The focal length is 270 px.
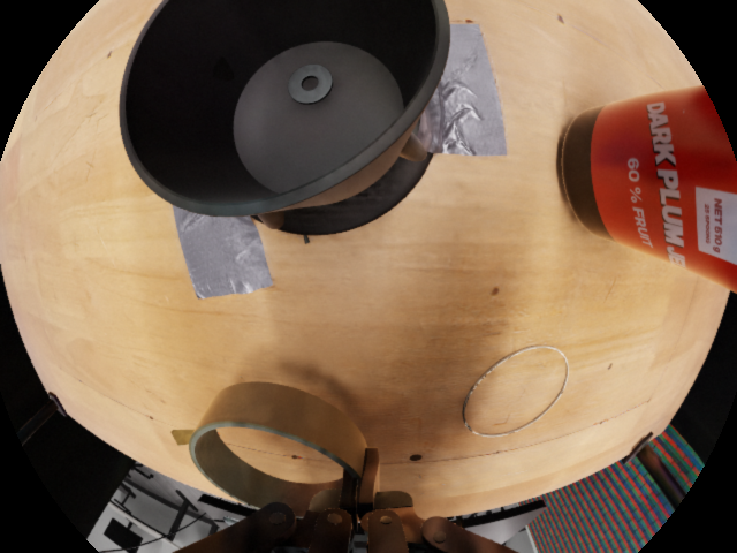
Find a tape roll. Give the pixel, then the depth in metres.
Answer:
(298,410), 0.091 metres

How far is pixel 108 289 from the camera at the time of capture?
0.124m

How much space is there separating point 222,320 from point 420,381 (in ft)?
0.372

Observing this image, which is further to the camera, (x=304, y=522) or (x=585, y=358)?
(x=585, y=358)

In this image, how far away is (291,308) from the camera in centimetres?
12.4

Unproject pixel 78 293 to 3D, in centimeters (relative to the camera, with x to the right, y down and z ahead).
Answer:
(-24.3, 1.4, 12.7)

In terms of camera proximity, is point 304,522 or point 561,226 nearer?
point 304,522

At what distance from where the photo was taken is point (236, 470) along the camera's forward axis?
4.18 inches

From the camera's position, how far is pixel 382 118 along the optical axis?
0.094 m

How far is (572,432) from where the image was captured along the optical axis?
0.162m

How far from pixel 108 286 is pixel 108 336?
0.052 metres

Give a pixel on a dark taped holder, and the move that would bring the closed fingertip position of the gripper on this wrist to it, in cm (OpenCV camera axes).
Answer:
(203, 138), offset (-5.6, -14.0, -3.5)

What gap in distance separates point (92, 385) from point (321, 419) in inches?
11.98

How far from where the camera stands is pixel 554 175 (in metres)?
0.102

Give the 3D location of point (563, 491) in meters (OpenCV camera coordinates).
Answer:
(0.782, 0.860, 0.604)

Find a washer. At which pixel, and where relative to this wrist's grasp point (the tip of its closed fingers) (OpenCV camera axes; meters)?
[325, 88], offset (-0.014, -0.166, -0.021)

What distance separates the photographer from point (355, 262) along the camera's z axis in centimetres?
11.7

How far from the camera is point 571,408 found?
15.1cm

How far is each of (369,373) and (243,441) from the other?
0.124 m
